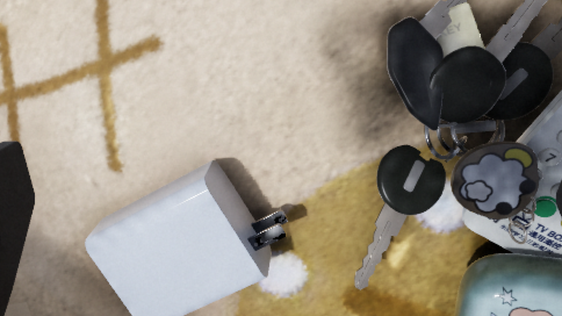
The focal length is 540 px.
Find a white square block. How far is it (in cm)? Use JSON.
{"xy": [187, 266], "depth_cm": 22.4}
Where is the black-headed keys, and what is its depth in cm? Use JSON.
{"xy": [474, 84], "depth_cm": 20.3}
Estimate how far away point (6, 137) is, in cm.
25.3
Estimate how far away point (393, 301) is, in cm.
24.2
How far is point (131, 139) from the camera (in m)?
0.237
